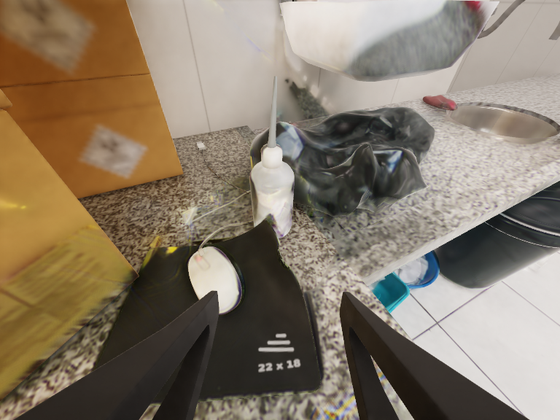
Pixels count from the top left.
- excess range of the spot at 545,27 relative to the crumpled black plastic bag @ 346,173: 0.638 m.
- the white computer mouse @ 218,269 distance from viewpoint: 0.256 m.
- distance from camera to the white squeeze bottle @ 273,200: 0.275 m.
